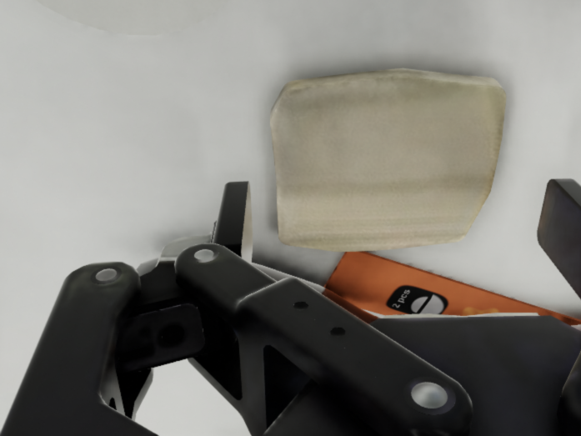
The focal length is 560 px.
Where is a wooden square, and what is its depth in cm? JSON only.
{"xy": [351, 136], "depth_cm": 16.9}
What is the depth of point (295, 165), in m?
0.174
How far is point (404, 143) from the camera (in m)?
0.172
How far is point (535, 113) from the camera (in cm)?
17.7
